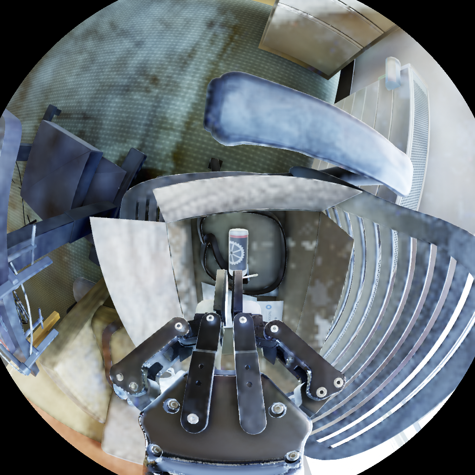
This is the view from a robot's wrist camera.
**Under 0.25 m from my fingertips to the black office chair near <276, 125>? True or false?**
True

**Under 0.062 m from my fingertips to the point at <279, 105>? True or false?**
False

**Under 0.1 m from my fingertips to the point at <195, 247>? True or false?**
False

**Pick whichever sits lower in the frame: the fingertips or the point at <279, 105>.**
The fingertips

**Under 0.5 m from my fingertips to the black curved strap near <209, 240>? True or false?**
True

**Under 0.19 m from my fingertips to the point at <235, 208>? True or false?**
True

